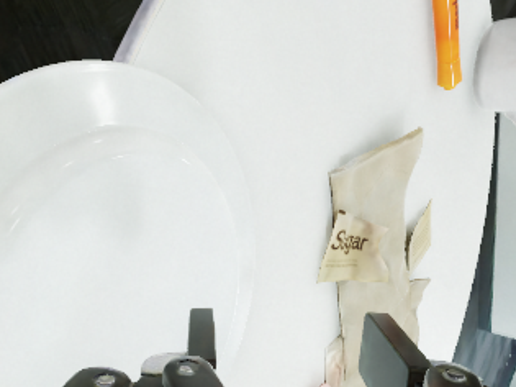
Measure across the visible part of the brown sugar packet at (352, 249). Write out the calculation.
True size ≈ 4.4 cm
Edges: (352, 215), (352, 280)
Size in pixels = 280 − 215 = 65 px
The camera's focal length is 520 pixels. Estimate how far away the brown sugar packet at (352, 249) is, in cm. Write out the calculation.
Depth = focal length × true size / size in pixels = 520 × 4.4 / 65 = 35.2 cm
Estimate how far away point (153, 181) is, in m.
0.20
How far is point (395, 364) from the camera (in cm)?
14.0
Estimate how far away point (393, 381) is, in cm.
14.0
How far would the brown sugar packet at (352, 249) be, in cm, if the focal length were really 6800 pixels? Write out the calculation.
Depth = focal length × true size / size in pixels = 6800 × 4.4 / 65 = 460.3 cm
